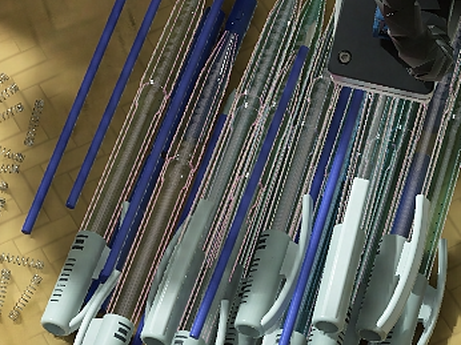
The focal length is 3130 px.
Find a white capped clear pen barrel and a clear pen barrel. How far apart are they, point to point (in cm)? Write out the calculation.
White capped clear pen barrel: pixel (331, 303), depth ≈ 95.9 cm
Clear pen barrel: pixel (123, 159), depth ≈ 100.7 cm
Offset in the image plane ≈ 7.5 cm
Depth offset = 100.7 - 95.9 = 4.8 cm
Distance = √(offset in the image plane² + depth offset²) = √(7.5² + 4.8²) = 8.9 cm
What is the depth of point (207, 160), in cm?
101.4
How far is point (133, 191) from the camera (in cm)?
100.6
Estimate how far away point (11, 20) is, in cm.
104.5
